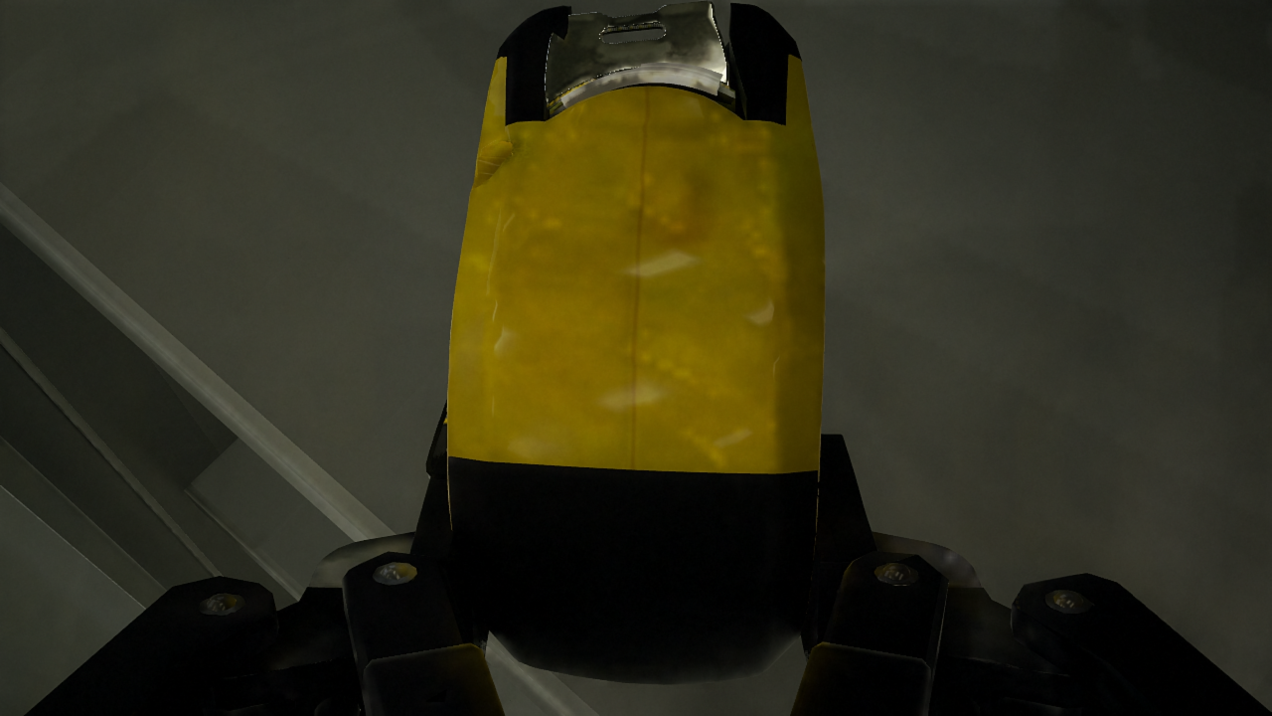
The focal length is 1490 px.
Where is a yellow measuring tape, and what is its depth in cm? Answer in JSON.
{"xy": [604, 421], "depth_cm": 17.0}
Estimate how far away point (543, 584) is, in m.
0.18
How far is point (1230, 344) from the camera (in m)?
0.30
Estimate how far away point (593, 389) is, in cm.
17.0
